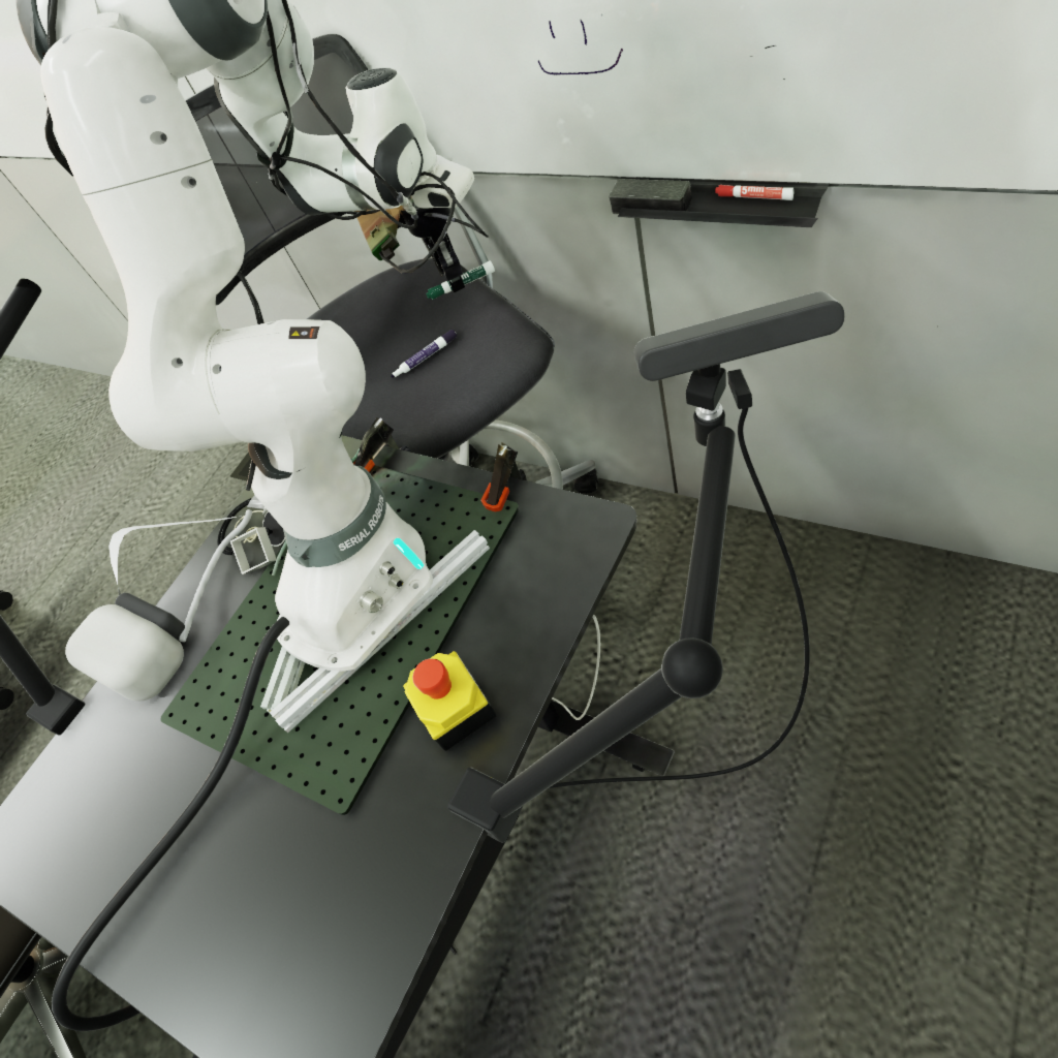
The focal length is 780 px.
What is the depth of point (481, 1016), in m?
1.48
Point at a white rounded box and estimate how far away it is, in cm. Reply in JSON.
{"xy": [137, 647], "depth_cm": 99.1}
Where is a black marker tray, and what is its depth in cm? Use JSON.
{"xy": [767, 214], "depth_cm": 121.5}
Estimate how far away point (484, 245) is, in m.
1.60
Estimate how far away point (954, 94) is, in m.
1.02
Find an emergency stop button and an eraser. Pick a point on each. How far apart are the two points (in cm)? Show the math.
Emergency stop button: pixel (461, 706), depth ≈ 85.7 cm
Eraser: pixel (668, 198), depth ≈ 124.5 cm
Difference across the image ≈ 77.8 cm
Depth difference = 124.5 - 85.7 = 38.8 cm
Total distance = √(difference across the image² + depth difference²) = √(77.8² + 38.8²) = 86.9 cm
